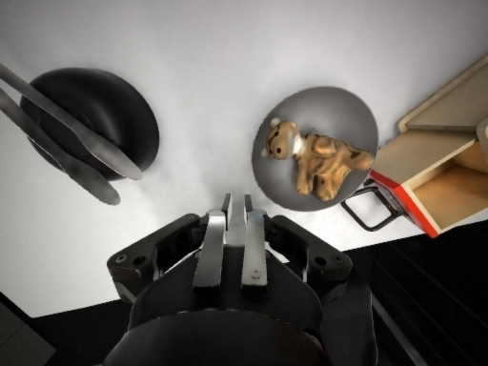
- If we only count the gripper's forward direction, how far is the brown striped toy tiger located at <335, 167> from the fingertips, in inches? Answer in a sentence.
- Projected onto the approach axis, the distance from the fingertips to the brown striped toy tiger located at <335, 167> comes to 2.8 inches.
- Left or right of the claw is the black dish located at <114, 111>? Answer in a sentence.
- Relative to the end effector, the black dish located at <114, 111> falls on the left.
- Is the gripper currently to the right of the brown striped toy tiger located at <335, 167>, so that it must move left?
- No.
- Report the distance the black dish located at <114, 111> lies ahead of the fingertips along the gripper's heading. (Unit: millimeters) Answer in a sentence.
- Depth-wise, along the approach, the black dish located at <114, 111> lies in front of the fingers by 69 millimeters.
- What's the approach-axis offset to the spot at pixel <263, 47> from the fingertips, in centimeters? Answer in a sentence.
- The remaining forward travel before the fingers are even with the spot at pixel <263, 47> is 12.6 centimeters.
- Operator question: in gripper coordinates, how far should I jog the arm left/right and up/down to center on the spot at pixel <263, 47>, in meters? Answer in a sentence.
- In the end effector's frame, pointing the fingers straight at the spot at pixel <263, 47> calls for a shift of 0.034 meters to the right and 0.180 meters up.
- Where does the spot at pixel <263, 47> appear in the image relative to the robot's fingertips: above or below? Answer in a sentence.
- In the image, the spot at pixel <263, 47> is above the robot's fingertips.
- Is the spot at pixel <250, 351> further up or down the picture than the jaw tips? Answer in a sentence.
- In the picture, the spot at pixel <250, 351> appears further down.
